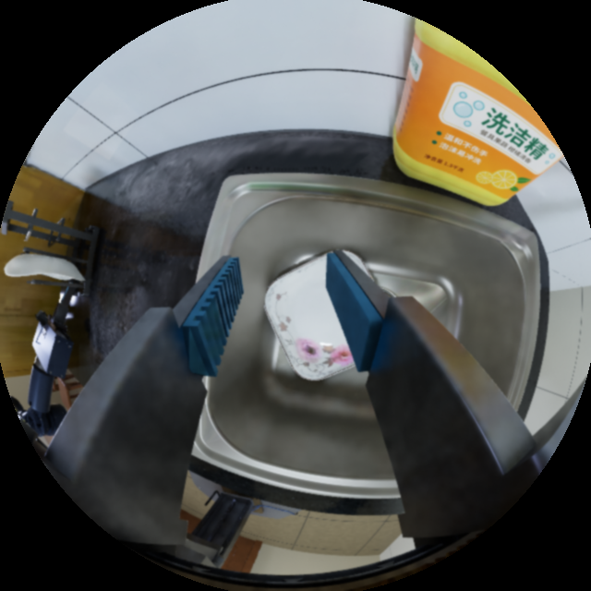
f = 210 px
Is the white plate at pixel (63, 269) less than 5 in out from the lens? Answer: nope
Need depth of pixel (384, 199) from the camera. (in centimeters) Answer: 18.7 cm
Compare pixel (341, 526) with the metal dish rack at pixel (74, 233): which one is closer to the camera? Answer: the metal dish rack at pixel (74, 233)
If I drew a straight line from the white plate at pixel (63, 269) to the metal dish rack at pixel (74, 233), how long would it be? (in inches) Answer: 3.0 in
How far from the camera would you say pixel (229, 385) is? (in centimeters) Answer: 25.9 cm
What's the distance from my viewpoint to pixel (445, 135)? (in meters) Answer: 0.093 m
